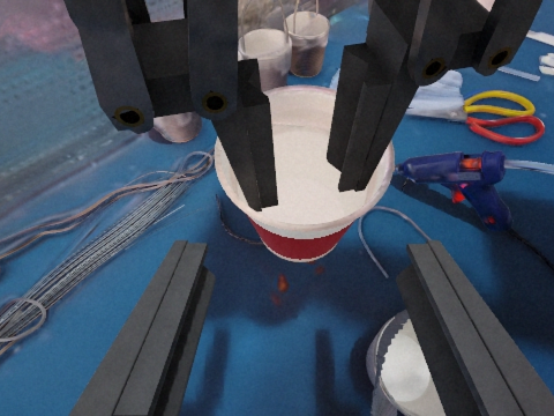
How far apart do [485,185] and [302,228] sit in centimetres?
26.8

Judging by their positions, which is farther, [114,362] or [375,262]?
[375,262]

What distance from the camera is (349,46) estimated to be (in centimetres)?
9.0

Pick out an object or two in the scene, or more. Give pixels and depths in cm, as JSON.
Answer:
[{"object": "blue hot glue gun", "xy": [468, 177], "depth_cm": 27.6}, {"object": "grey pleated strip", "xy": [381, 400], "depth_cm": 18.7}]

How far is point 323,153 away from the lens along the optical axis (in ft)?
0.53

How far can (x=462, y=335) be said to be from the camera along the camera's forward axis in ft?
0.25

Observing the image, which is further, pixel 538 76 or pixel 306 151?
pixel 538 76

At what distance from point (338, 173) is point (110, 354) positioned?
0.436 ft

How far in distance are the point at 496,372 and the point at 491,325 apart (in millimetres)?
13

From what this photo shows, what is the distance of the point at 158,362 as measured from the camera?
0.243 feet

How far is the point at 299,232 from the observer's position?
11.1 centimetres

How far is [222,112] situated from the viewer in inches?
2.80

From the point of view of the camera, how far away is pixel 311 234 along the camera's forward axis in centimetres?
11.2

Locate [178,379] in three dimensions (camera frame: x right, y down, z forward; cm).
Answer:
(-2.9, 5.0, 8.6)

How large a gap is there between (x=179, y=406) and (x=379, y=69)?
0.373 feet

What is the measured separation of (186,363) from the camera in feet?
0.30

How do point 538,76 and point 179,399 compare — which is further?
point 538,76

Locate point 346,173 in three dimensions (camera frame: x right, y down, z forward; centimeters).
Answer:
(2.9, -1.4, 11.6)
